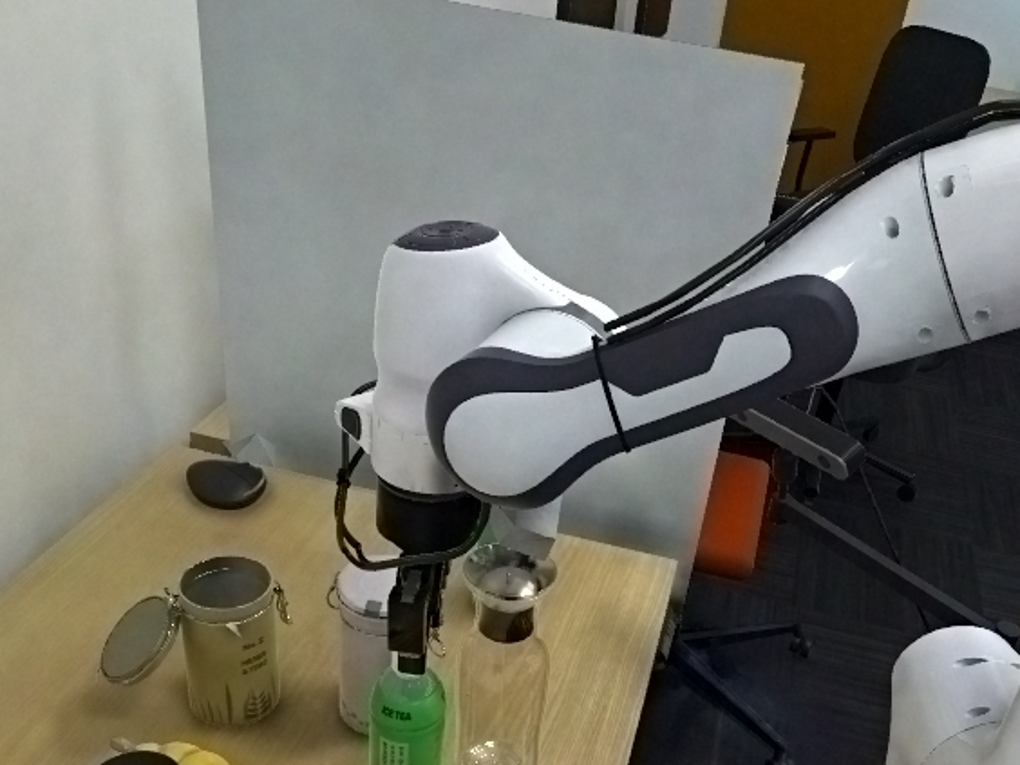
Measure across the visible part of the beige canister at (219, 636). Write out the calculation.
Actual size ≈ 14.6 cm
Opposite edges: (134, 604), (278, 659)
Size in pixels = √((278 − 134)² + (659 − 604)²) = 154 px
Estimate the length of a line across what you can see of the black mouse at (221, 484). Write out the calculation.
Actual size ≈ 9.9 cm
Opposite edges: (188, 484), (267, 484)
Size in pixels = 267 − 188 = 79 px
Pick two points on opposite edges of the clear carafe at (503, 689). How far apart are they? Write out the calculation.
Actual size ≈ 8.5 cm
Opposite edges: (454, 686), (547, 693)
Size in pixels = √((547 − 454)² + (693 − 686)²) = 93 px
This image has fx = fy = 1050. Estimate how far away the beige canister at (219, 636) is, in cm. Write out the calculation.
Distance from the camera = focal length × actual size / size in pixels = 1050 × 14.6 / 154 = 99.5 cm
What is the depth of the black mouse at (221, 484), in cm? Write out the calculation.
Distance from the camera = focal length × actual size / size in pixels = 1050 × 9.9 / 79 = 131.6 cm
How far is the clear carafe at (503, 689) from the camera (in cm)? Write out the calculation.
Distance from the camera = focal length × actual size / size in pixels = 1050 × 8.5 / 93 = 96.0 cm
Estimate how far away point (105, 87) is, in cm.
122.3
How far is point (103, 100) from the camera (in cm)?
122.5
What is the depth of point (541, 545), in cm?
73.4
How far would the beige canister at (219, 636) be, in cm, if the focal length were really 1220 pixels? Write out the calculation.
Distance from the camera = focal length × actual size / size in pixels = 1220 × 14.6 / 154 = 115.7 cm
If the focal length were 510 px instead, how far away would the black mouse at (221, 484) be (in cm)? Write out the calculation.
Distance from the camera = focal length × actual size / size in pixels = 510 × 9.9 / 79 = 63.9 cm
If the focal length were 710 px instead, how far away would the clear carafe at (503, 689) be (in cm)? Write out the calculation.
Distance from the camera = focal length × actual size / size in pixels = 710 × 8.5 / 93 = 64.9 cm
